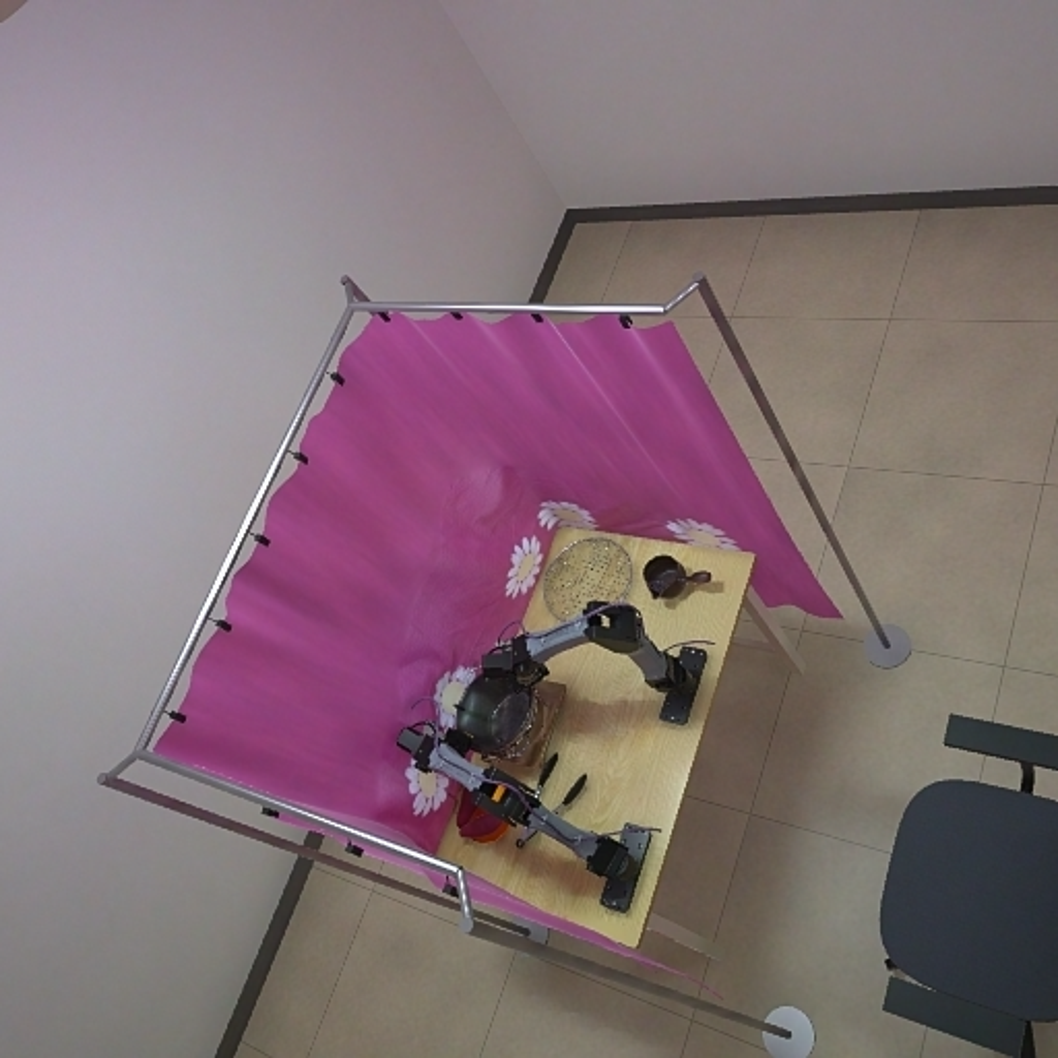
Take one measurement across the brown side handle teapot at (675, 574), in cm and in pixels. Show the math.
Physical span ≈ 10.7 cm
Endpoints: (665, 553), (683, 590)
Span in the image = sqrt((683 - 665)^2 + (590 - 553)^2) = 41 px
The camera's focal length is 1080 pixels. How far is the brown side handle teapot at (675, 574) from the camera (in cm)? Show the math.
Depth = focal length * physical span / span in the image = 1080 * 10.7 / 41 = 281.9 cm
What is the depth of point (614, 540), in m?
3.000
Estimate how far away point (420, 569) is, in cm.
257.6
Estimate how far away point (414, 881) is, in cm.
364.1
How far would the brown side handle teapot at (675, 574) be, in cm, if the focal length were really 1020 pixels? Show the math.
Depth = focal length * physical span / span in the image = 1020 * 10.7 / 41 = 266.2 cm
